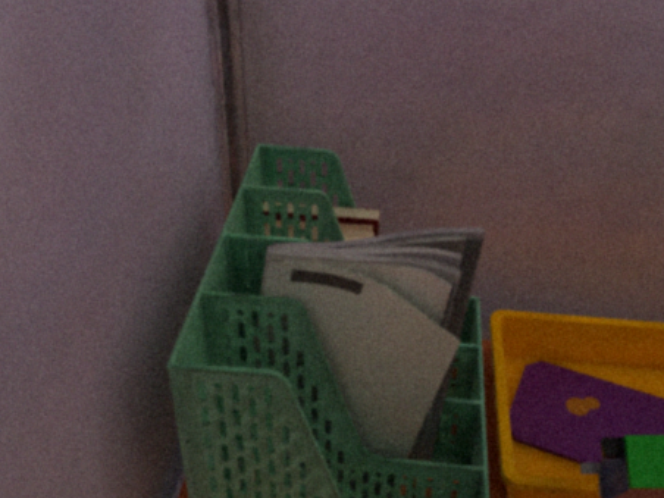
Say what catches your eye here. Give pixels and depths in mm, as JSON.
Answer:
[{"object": "document sleeve", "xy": [382, 348], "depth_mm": 661}, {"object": "green divided basket", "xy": [234, 287], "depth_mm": 734}, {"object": "thin flat sheets", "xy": [415, 266], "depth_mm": 624}]

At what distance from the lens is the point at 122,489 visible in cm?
67.6

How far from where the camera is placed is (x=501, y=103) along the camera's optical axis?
0.841m

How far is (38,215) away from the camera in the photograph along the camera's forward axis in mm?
476

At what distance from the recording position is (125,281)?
635mm

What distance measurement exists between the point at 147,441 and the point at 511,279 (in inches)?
19.48

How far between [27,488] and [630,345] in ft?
2.305

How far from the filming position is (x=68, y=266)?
20.65 inches

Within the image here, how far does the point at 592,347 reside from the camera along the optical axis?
0.938 metres

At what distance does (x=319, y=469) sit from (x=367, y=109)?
41.4 centimetres

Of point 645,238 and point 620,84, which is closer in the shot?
point 620,84

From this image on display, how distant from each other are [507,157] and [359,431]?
0.360 metres

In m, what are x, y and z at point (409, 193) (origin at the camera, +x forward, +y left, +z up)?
(0.927, -0.093, 0.067)

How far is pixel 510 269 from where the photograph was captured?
3.205 ft

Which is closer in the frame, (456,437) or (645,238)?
(456,437)

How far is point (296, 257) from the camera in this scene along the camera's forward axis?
0.604 m

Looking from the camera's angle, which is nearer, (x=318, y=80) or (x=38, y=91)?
(x=38, y=91)

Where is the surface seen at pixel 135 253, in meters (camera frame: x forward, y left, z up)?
(0.653, 0.163, -0.003)
